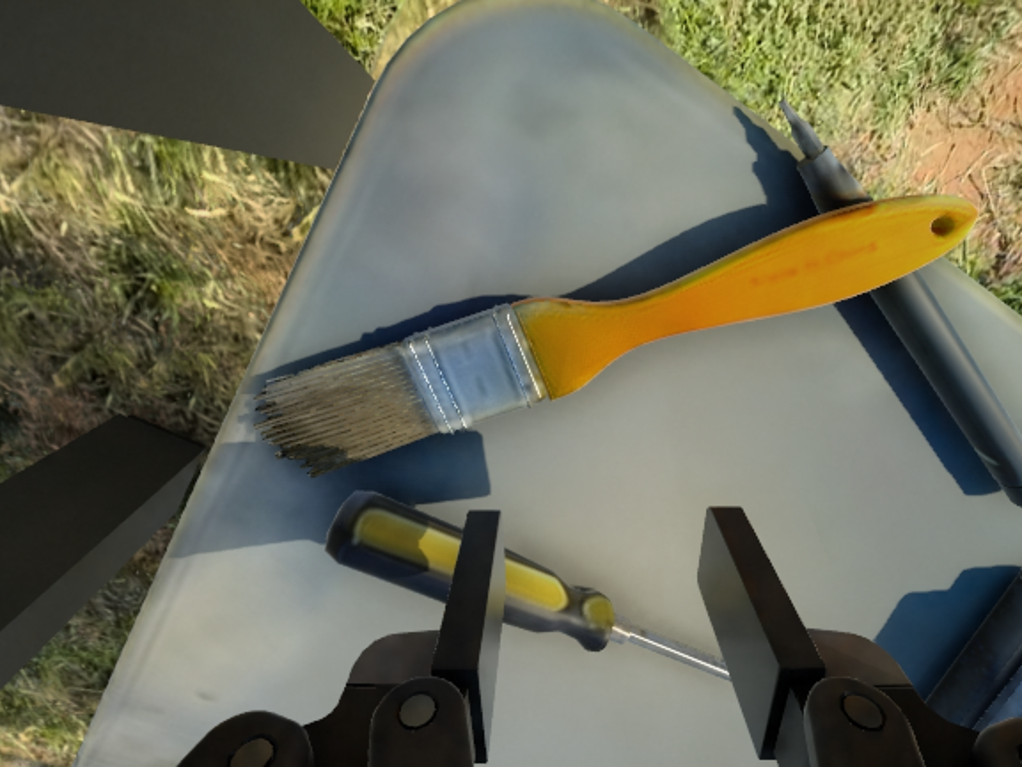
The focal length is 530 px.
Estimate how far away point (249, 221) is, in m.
0.77
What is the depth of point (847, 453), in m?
0.16
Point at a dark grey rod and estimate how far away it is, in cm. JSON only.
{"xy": [957, 368], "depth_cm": 14.3}
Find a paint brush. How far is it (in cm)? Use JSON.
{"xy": [476, 364], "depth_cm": 13.0}
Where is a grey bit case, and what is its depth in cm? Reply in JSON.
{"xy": [983, 668], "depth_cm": 18.3}
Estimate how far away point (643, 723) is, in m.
0.20
